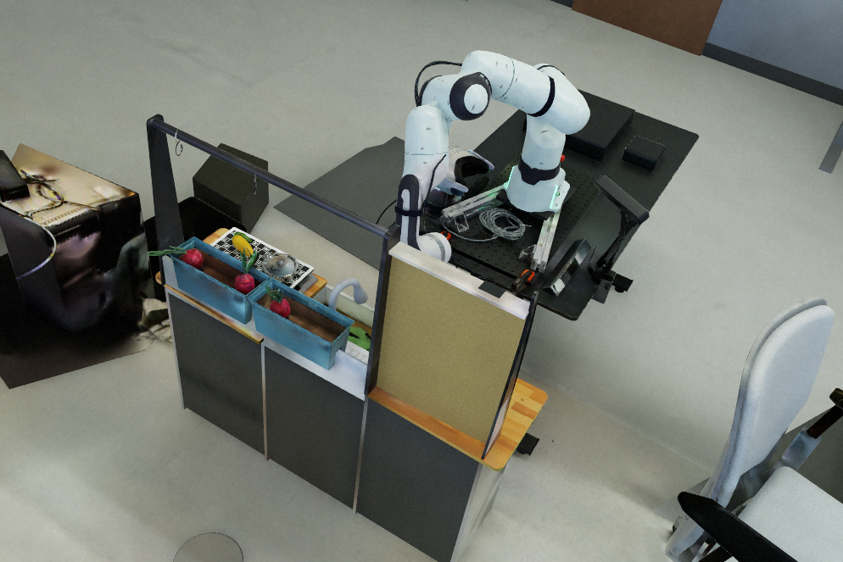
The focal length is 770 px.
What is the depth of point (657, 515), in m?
2.491
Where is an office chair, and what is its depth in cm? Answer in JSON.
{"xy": [755, 556], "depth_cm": 154.7}
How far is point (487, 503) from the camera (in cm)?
228.6
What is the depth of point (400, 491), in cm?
215.2
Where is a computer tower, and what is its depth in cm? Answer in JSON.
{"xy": [69, 239], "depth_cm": 250.2}
